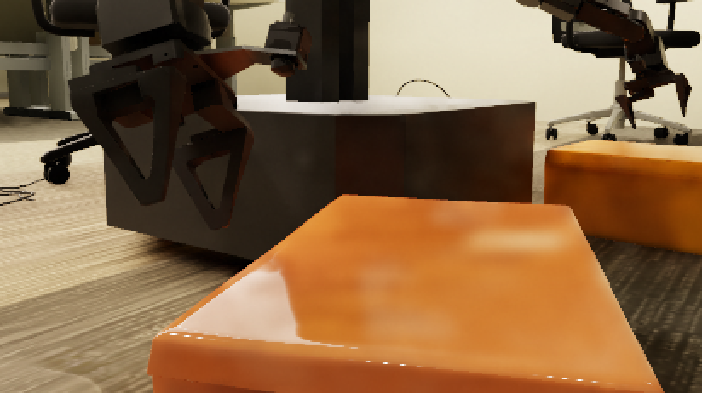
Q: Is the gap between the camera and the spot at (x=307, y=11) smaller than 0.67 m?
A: no
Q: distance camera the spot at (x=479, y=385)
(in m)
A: about 0.299 m
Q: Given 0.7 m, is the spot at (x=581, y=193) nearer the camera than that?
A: no
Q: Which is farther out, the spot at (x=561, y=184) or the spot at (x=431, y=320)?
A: the spot at (x=561, y=184)
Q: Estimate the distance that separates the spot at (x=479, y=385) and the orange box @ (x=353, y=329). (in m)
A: about 0.077 m
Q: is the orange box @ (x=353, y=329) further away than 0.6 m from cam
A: no
